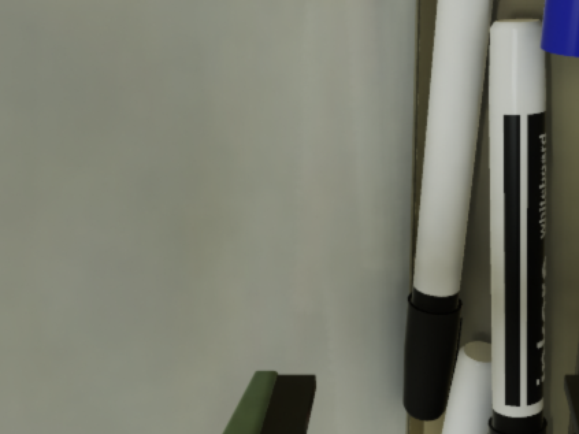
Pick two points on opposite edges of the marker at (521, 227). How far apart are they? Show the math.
Physical span: about 1.3 cm
Opposite edges: (490, 227), (545, 227)
Span in pixels = 545 - 490 = 55 px
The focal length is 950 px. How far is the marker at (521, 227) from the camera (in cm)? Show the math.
Distance = focal length * physical span / span in pixels = 950 * 1.3 / 55 = 22.5 cm
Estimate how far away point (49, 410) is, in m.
0.196
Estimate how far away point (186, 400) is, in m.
0.221
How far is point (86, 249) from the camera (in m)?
0.190
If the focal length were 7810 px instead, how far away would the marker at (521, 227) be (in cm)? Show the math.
Distance = focal length * physical span / span in pixels = 7810 * 1.3 / 55 = 184.6 cm
